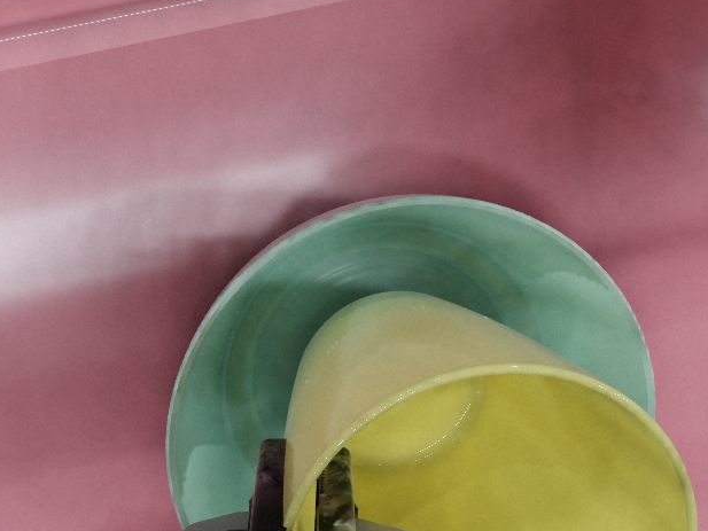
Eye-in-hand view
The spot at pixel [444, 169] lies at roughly 0.221 m from the camera.
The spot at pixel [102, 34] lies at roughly 0.199 m from the camera.
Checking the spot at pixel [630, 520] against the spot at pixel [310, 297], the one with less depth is the spot at pixel [630, 520].
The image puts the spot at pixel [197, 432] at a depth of 0.202 m.
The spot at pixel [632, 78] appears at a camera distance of 0.224 m.
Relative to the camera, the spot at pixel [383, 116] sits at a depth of 0.215 m.
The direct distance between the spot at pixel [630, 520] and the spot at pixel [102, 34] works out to 0.169 m.
